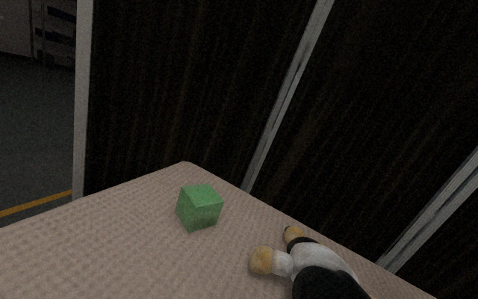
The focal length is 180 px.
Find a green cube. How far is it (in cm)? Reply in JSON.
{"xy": [193, 214], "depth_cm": 26.4}
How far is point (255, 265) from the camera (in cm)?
23.9
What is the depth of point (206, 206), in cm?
27.3
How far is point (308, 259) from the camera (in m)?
0.230
